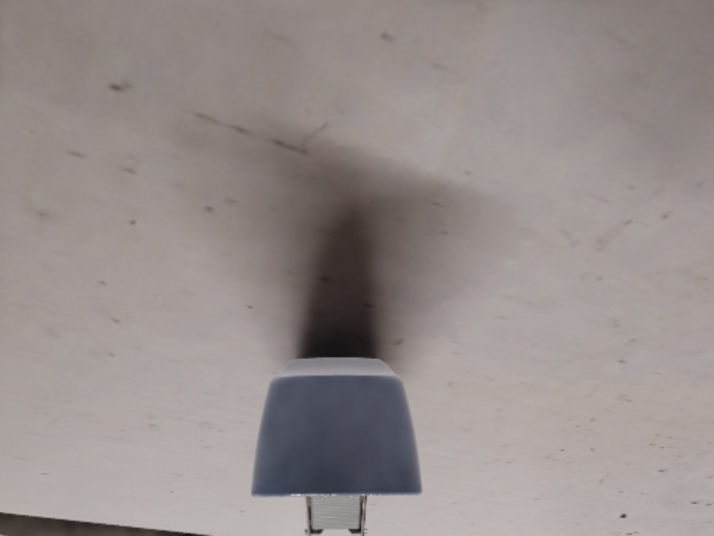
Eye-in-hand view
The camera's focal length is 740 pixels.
the blue stapler at (x=325, y=436) camera depth ... 11 cm
point (x=315, y=311) camera depth ... 14 cm
point (x=21, y=392) camera depth ... 17 cm
point (x=697, y=384) camera depth ... 18 cm
point (x=678, y=36) camera depth ... 9 cm
point (x=283, y=184) camera depth ... 11 cm
distance from camera to point (x=92, y=387) ... 17 cm
